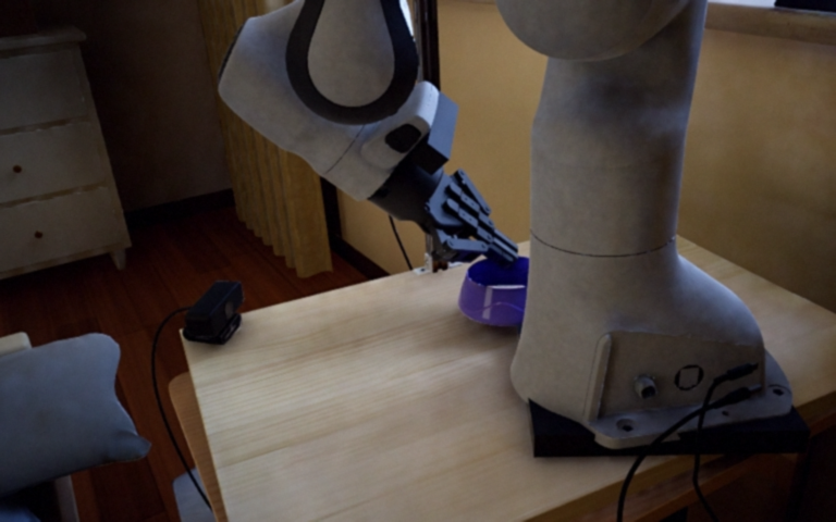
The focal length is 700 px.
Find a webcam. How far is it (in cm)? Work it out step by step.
Pixel: (216, 312)
Opposite edges: (211, 343), (215, 282)
Apparent size = √((215 - 211)² + (343 - 282)²) = 61 px
Real size ≈ 6.6 cm
Distance = focal length × real size / apparent size = 700 × 6.6 / 61 = 75.7 cm
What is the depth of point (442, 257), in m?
0.68
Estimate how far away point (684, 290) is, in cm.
52.2
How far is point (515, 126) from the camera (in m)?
1.47
